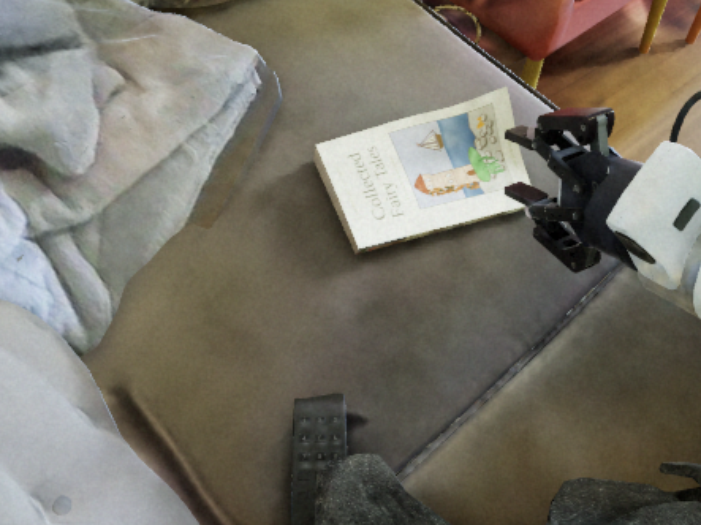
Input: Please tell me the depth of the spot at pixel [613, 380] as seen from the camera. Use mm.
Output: 562 mm
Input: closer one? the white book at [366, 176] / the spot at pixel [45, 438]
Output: The spot at pixel [45, 438]
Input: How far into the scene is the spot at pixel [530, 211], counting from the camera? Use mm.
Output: 566 mm
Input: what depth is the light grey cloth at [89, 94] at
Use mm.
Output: 611 mm
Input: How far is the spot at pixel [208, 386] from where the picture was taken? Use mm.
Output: 547 mm
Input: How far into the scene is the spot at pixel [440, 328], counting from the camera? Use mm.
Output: 586 mm
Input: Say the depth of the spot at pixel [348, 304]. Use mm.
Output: 589 mm
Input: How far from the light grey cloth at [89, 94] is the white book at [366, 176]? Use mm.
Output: 268 mm
